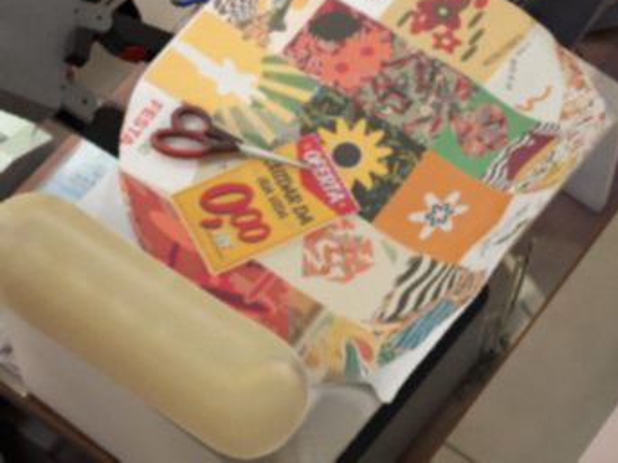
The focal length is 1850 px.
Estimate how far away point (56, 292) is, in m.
1.871
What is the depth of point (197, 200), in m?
2.051
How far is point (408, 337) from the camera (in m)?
1.967
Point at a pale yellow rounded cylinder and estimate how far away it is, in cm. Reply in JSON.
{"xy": [130, 332], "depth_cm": 185.3}
